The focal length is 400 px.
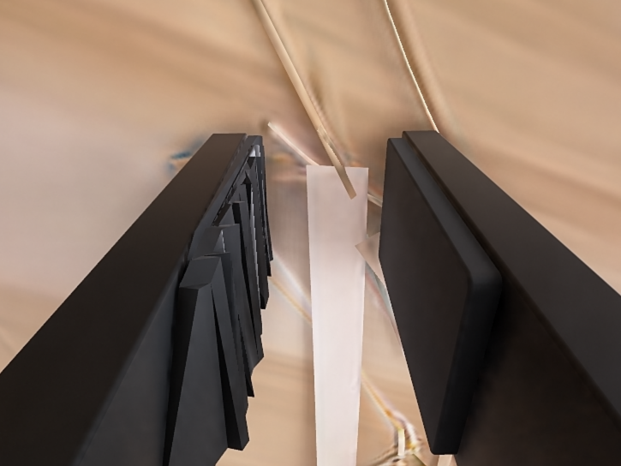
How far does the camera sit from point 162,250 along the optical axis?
1.54 inches

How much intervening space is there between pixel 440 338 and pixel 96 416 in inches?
1.35

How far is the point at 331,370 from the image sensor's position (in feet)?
0.362

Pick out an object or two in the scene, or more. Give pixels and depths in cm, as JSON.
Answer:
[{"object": "pale flat strip", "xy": [329, 209], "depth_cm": 8.6}]

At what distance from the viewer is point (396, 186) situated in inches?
2.66

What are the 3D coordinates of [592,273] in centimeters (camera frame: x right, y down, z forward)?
(2.5, 0.4, 3.5)

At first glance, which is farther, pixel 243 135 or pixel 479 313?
pixel 243 135

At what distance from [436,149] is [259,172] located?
2.9cm

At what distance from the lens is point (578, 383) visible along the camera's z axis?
0.026m

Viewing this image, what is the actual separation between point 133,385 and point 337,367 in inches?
3.48

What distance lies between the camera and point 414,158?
0.064 metres

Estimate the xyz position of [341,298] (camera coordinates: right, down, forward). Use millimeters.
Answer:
(8, 16, 97)

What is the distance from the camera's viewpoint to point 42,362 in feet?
0.089

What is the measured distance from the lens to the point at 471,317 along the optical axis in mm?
38

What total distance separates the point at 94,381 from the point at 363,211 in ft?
0.218

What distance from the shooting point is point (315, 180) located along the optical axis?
8.3 cm

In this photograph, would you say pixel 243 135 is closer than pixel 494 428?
No

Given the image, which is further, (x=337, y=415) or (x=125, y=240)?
(x=337, y=415)
